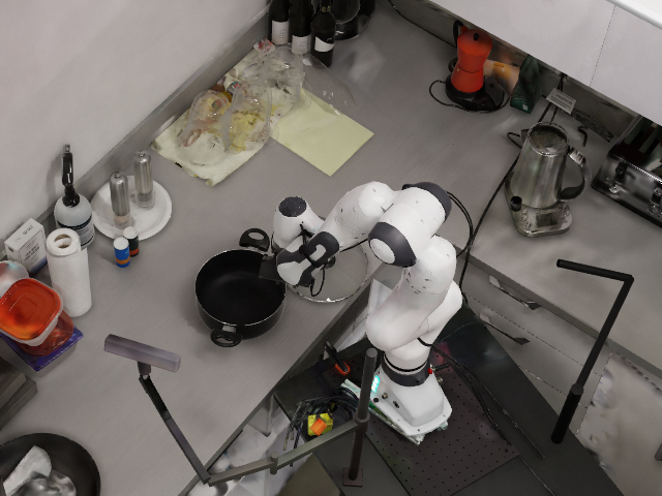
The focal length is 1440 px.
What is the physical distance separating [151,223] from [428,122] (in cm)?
89.5

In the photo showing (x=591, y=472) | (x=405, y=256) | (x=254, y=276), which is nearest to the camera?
(x=405, y=256)

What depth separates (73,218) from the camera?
3.848 m

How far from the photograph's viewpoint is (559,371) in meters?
4.207

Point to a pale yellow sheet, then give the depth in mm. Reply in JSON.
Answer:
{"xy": [307, 141], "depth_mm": 4224}

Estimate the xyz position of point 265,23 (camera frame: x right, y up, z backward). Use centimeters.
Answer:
(-20.1, 69.0, -441.1)

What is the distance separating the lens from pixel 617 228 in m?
4.113

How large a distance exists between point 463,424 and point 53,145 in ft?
4.226

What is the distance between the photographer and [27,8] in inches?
130.98

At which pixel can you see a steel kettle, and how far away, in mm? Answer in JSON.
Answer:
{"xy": [532, 183], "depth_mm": 4024}

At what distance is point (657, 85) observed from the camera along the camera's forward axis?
3.603m

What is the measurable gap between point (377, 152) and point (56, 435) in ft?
4.210

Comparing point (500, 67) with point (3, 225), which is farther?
point (500, 67)

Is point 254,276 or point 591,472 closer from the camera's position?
point 591,472

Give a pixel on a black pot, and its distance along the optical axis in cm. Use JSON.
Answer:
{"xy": [227, 290], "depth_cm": 390.8}

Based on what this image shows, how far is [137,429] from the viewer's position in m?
3.656

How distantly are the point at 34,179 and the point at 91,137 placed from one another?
0.731ft

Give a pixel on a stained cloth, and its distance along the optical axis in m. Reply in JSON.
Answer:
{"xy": [172, 133], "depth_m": 4.200}

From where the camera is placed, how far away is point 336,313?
389.1 cm

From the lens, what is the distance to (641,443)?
420.0cm

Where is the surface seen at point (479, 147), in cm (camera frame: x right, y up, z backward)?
(43.9, 29.8, -425.4)
